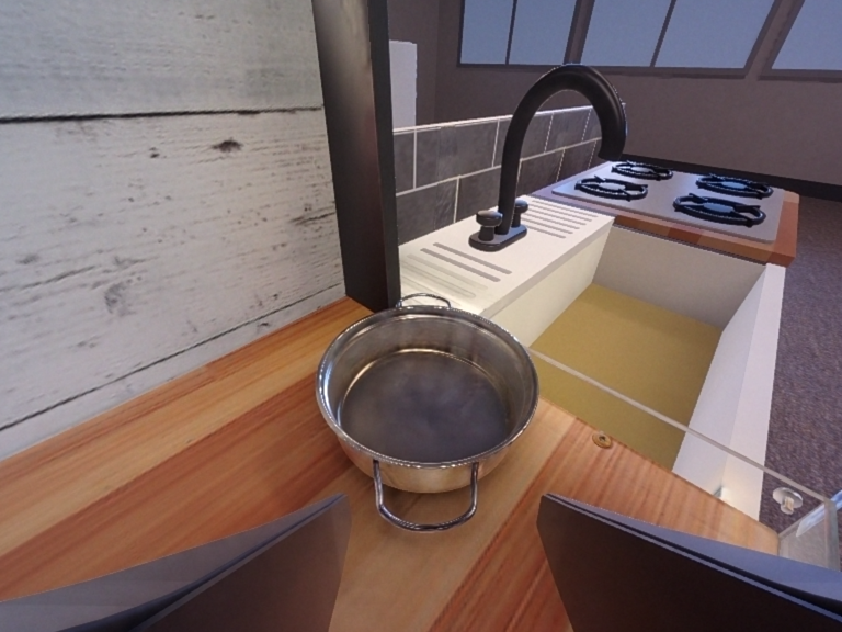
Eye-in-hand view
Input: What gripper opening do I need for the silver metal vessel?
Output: Something like 3.6 in.
